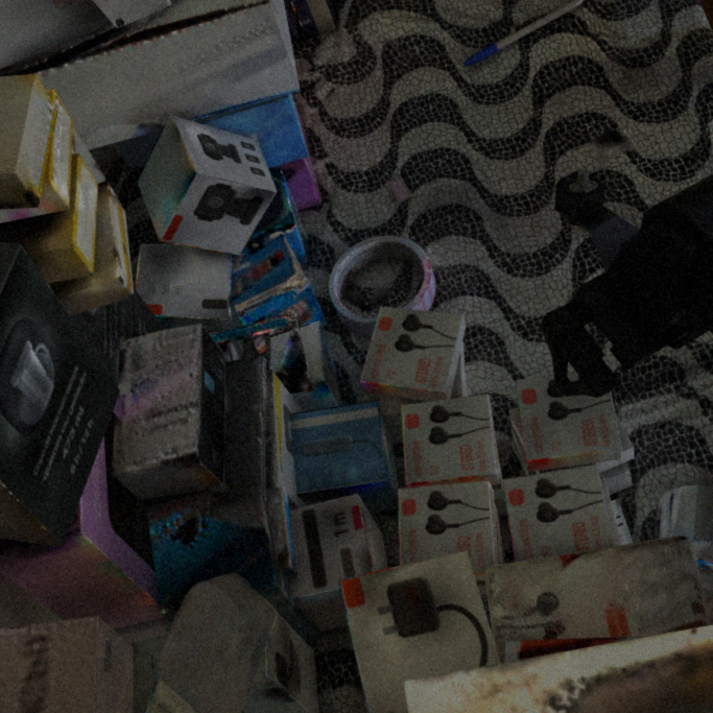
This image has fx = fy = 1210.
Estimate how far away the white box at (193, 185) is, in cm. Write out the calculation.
Physical size ≈ 12.1 cm
Opposite edges: (143, 171), (267, 207)
Size in the image = √((267 - 143)² + (207 - 171)²) = 129 px
Distance from the camera = focal length × physical size / size in the image = 1210 × 12.1 / 129 = 113.5 cm
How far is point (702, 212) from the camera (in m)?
0.720
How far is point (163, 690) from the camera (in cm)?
81.4
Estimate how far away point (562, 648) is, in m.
0.813
